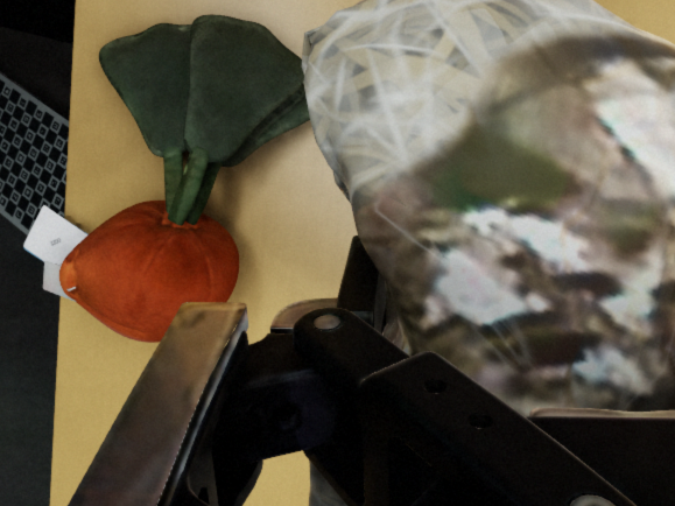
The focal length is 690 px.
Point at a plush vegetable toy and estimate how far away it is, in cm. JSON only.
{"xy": [162, 79], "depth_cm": 38.6}
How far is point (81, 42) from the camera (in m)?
0.401
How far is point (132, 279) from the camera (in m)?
0.346
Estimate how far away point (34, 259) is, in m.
1.178
